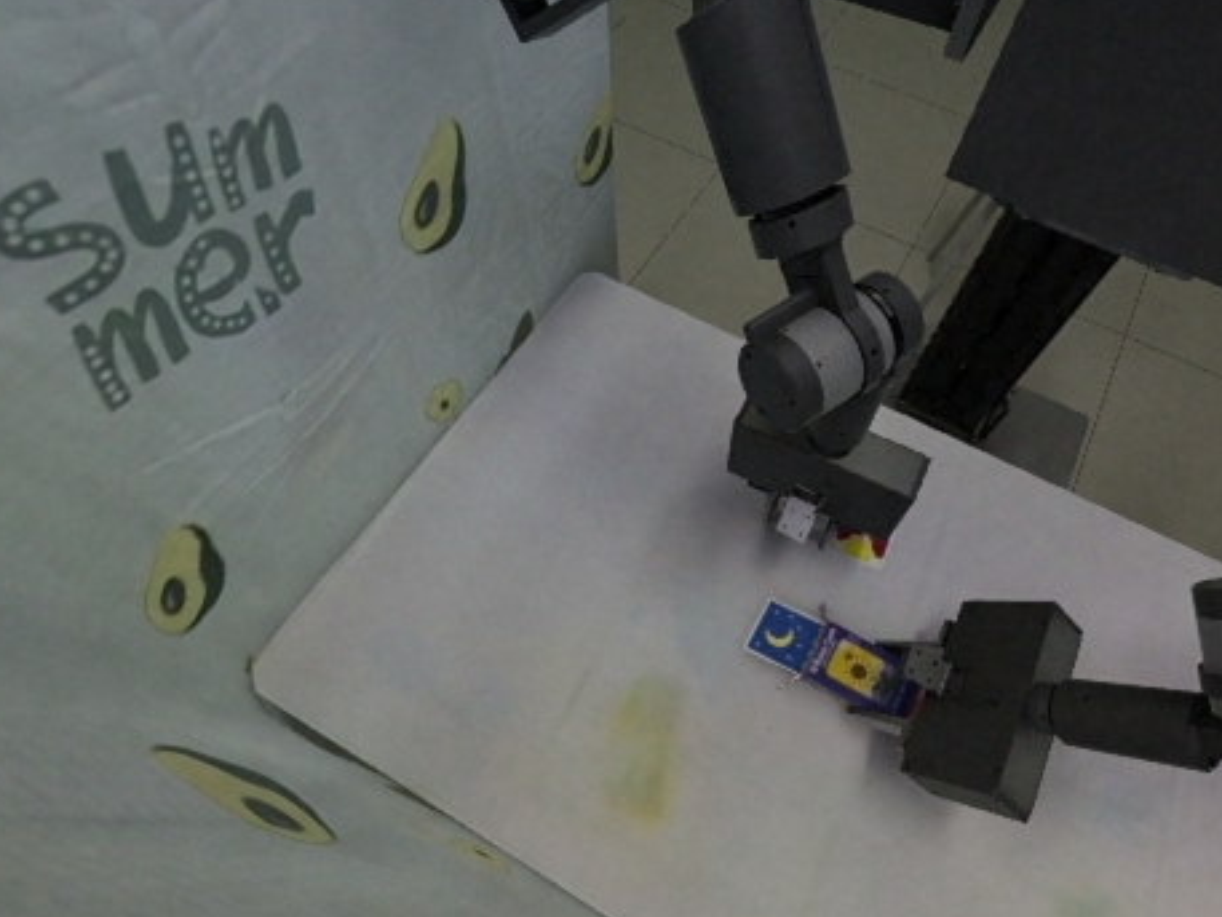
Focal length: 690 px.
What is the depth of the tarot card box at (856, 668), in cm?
61.1
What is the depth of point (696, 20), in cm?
32.0
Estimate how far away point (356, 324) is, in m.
0.551
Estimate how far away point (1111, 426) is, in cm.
169.2
